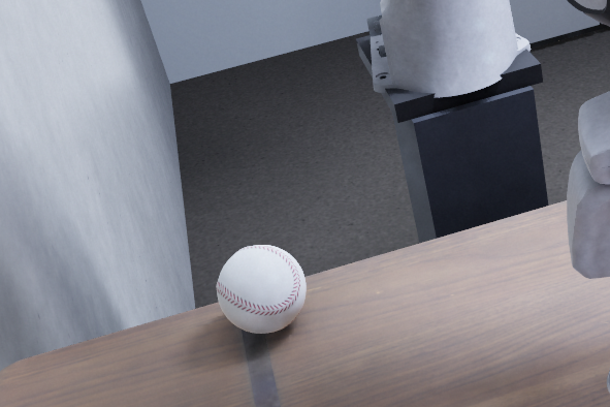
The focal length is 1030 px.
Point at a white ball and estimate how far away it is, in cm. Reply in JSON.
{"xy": [266, 294], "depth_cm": 80.8}
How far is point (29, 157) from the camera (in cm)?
124.2
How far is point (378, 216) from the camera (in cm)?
258.3
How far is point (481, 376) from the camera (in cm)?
76.5
